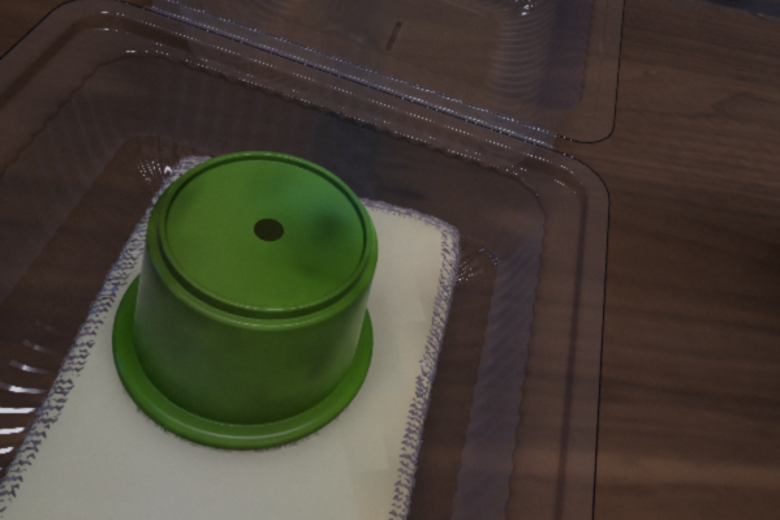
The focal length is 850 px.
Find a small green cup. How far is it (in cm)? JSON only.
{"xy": [208, 309], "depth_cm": 13.7}
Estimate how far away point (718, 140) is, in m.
0.320
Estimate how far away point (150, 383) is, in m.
0.156
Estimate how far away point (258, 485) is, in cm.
15.4
